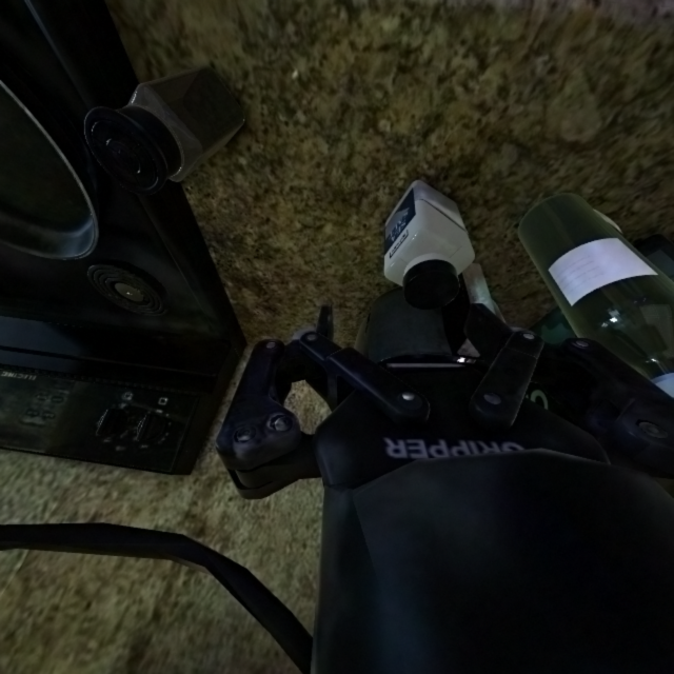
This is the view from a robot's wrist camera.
**Question:** Is the pepper container seen at (129, 143) less than 9.5 centimeters away from the gripper tips or not? Answer yes or no.
**Answer:** No

**Question:** Does the sea salt container seen at (410, 254) appear on the left or right relative to the tool tip? Reply in plain English.
**Answer:** The sea salt container seen at (410, 254)? right.

**Question:** Tell me the gap between the fingertips and the point at (489, 77). Answer in cm. Reply in plain English.
**Answer:** approx 27.4 centimeters

**Question:** fingertips to the sea salt container seen at (410, 254), forward component along the gripper's pointing direction only? Answer in cm. Reply in plain English.
**Answer:** Around 11.8 centimeters to go.

**Question:** How far do the arm's fingertips sit from the point at (390, 0)? Answer in cm. Reply in plain English.
**Answer:** The gap is 28.1 centimeters.

**Question:** sideways offset the point at (503, 299) vs gripper
Answer in cm. Reply in plain English.
**Answer:** It comes to 26.1 centimeters to the right.

**Question:** How far away does the point at (503, 299) sit from the point where this was shot? Answer in cm. Reply in plain English.
**Answer:** Estimated at 45.8 centimeters.

